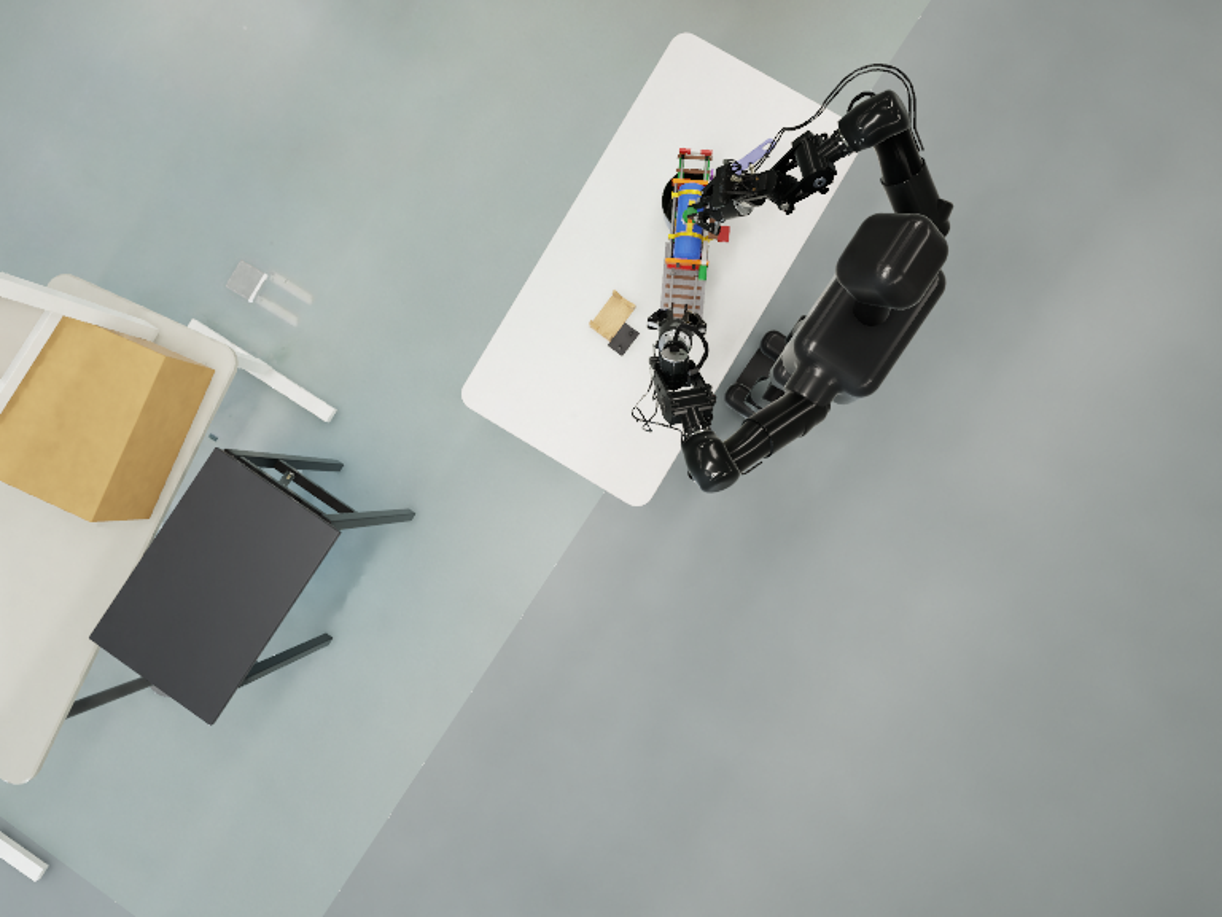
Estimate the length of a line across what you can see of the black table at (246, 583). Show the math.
Physical span ≈ 94.1 cm
Endpoints: (170, 697), (330, 458)
Apparent span = √((330 - 170)² + (697 - 458)²) = 288 px
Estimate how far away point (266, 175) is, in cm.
302.9
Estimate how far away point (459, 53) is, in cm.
301.1
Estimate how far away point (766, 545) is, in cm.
288.1
